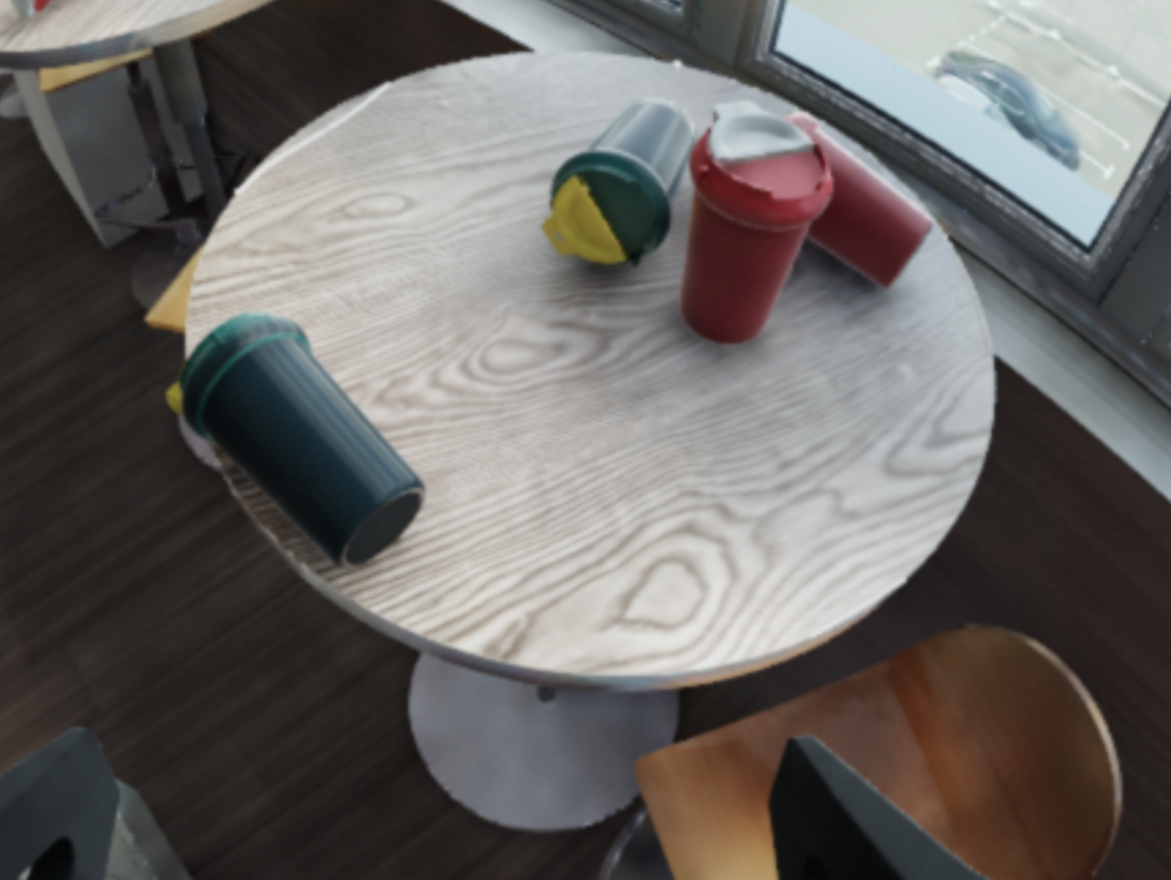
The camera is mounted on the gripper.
Find the true width of the red cup near x=763, y=202. Give it in inches. Round it. 3 inches
Tell me the distance between the camera and the red cup near x=763, y=202. Give it in inches. Round it. 17 inches
